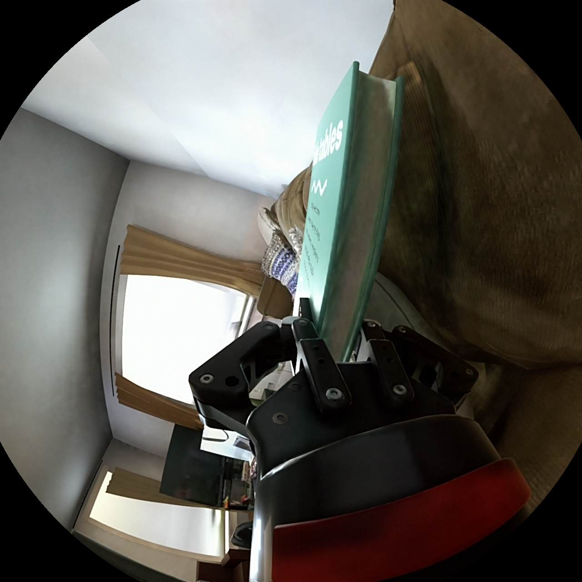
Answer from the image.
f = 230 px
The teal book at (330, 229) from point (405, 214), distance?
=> Around 11.3 cm, point to point.
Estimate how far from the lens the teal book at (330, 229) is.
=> About 10.8 cm.
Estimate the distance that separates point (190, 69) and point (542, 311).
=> It's about 73.3 cm.
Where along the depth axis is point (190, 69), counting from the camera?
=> Somewhere near 32.5 cm.
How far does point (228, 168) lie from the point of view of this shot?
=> Close to 129.4 cm.
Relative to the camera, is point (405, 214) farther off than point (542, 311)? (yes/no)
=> Yes
